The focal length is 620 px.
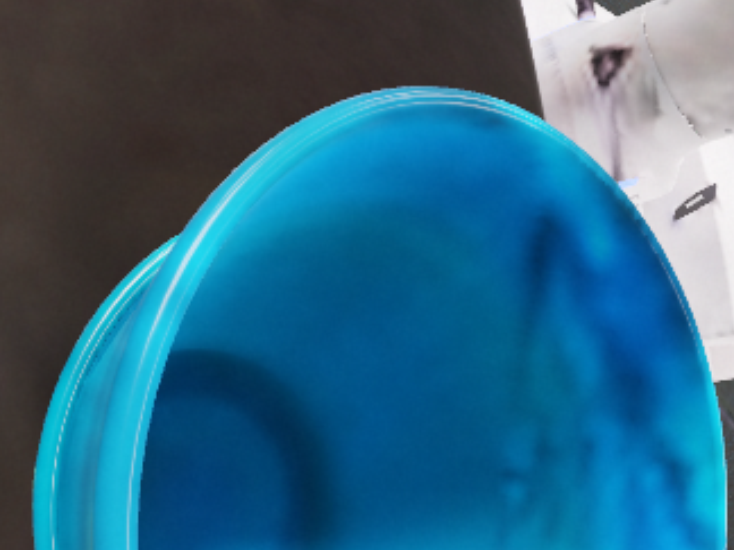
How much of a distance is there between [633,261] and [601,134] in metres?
0.371

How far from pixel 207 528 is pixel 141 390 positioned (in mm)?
93

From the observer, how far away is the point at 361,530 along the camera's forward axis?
0.376 ft

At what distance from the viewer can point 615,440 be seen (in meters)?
0.081

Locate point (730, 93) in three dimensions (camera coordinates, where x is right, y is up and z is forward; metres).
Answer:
(0.220, 0.123, 0.335)

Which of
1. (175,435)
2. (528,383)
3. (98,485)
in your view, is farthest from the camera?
(175,435)

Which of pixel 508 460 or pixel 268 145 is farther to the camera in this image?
pixel 508 460

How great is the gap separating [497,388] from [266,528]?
5.8 cm

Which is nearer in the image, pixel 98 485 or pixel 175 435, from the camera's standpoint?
pixel 98 485

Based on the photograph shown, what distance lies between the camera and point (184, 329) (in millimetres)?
100

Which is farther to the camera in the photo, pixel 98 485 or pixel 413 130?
pixel 413 130

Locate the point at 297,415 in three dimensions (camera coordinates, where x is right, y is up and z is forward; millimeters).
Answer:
(-15, -29, 126)

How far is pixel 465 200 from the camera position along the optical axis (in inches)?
2.80

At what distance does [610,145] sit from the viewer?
407 millimetres

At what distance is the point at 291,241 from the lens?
7.6 cm

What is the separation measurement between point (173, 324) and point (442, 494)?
0.084 m

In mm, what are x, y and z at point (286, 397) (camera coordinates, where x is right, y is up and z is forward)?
(-17, -25, 125)

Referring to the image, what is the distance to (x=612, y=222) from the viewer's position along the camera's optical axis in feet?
0.225

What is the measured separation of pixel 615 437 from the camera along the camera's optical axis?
81mm

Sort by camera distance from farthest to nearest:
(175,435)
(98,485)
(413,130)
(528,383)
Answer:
(175,435)
(528,383)
(413,130)
(98,485)

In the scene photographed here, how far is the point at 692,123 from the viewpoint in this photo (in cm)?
36.7

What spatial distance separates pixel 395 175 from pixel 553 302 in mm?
32

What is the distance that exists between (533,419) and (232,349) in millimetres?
58
